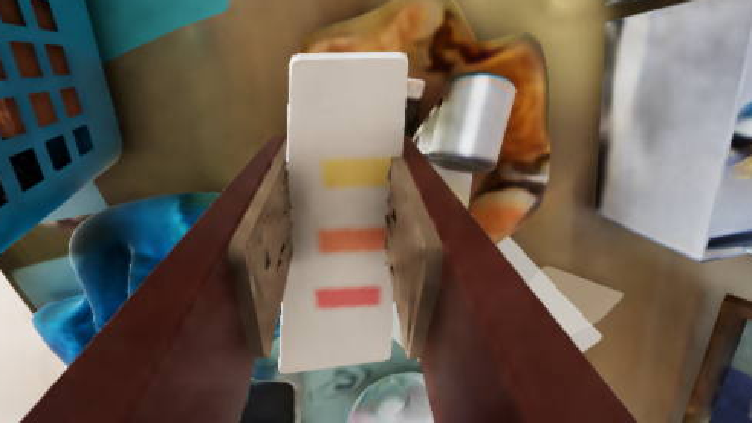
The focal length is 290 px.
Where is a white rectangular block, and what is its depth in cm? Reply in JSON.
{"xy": [327, 141], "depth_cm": 5.6}
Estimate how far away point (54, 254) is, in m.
0.192
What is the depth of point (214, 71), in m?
0.161
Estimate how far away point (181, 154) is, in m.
0.175
